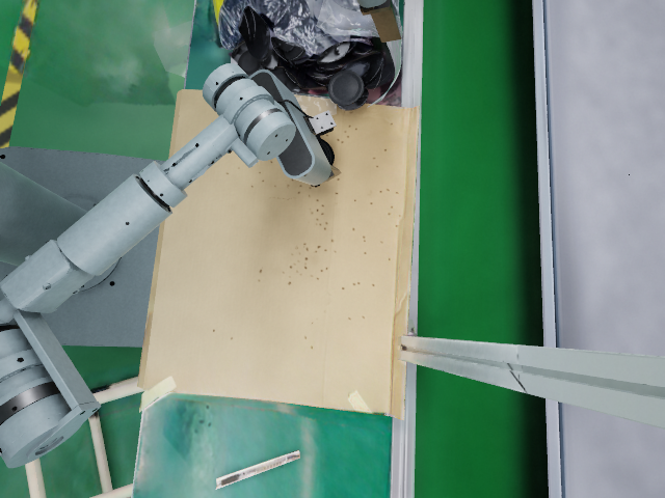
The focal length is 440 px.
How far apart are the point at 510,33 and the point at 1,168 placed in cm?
100.1

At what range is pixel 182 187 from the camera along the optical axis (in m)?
0.440

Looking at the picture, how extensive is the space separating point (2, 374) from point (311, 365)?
0.440 m

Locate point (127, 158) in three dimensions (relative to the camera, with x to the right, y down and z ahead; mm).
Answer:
(-553, -245, 1174)

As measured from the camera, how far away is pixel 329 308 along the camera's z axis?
0.755 meters

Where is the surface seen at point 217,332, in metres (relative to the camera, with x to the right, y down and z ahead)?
(-0.192, 0.140, 0.727)

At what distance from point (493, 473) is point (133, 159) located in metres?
1.117

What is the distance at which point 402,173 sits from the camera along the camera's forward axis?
0.802 meters

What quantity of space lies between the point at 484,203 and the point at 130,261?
0.875m

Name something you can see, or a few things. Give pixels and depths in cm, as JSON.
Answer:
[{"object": "thin white strip", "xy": [256, 468], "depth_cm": 70.3}]

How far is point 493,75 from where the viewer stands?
0.909 metres

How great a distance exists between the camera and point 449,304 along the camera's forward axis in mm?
808

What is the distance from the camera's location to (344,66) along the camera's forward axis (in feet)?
2.629

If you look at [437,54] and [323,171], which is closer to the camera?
[323,171]

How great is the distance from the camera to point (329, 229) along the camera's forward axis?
779mm

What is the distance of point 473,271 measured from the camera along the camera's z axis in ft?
2.710

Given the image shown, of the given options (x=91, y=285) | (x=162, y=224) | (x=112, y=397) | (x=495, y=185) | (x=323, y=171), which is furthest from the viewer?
(x=91, y=285)

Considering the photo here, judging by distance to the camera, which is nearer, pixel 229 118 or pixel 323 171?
pixel 229 118
